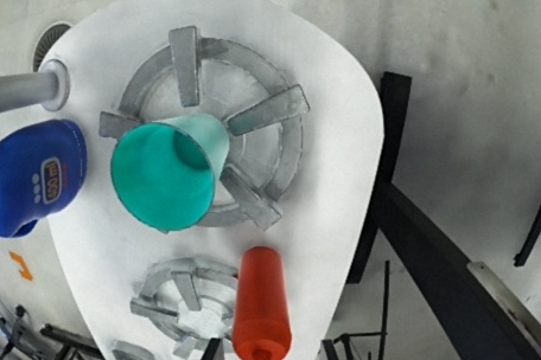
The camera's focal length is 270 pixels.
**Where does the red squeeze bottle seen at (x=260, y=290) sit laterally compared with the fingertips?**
I'd say 0.7 cm left.

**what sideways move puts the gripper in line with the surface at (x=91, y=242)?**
About 17.4 cm left, I think.

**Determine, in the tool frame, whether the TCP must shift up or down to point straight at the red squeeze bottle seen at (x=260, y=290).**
Move up.

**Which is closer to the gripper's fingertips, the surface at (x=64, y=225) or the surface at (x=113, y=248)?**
closer: the surface at (x=113, y=248)

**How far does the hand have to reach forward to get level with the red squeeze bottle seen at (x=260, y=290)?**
1.3 cm along the approach axis.

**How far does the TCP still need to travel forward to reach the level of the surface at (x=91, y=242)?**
About 6.8 cm along the axis.

